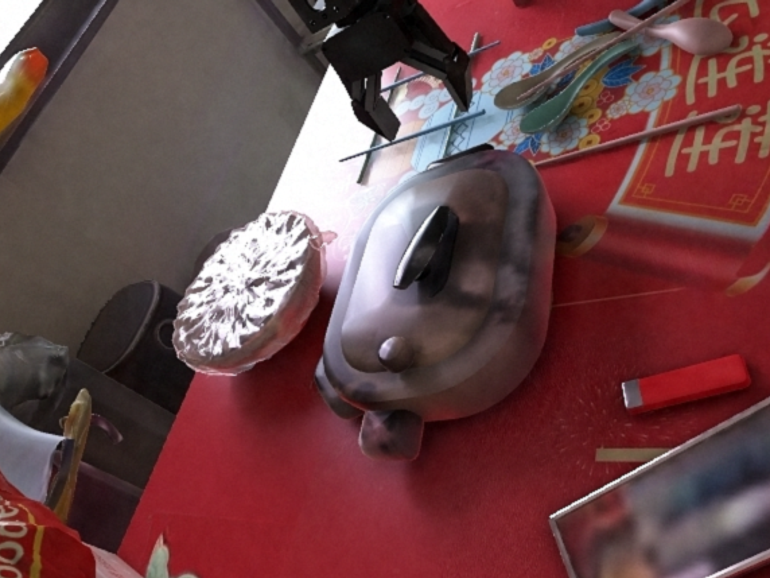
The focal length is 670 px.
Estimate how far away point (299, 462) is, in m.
0.661
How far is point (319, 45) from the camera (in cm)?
216.3
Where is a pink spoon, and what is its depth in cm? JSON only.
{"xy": [683, 30], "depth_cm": 64.4}
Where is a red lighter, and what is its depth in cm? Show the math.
Location: (693, 387)
Edges: (681, 368), (690, 401)
Size in pixels = √((690 - 681)² + (401 - 368)²) = 34 px
Physical size ≈ 2.4 cm
Depth = focal length · physical size / size in pixels = 670 · 2.4 / 34 = 47.3 cm
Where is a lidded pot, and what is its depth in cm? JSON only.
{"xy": [514, 353], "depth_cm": 51.6}
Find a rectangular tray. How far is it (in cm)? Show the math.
Location: (672, 555)
Edges: (673, 450), (741, 576)
Size in pixels = √((741 - 673)² + (576 - 450)²) = 143 px
Physical size ≈ 8.4 cm
Depth = focal length · physical size / size in pixels = 670 · 8.4 / 143 = 39.4 cm
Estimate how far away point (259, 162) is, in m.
2.110
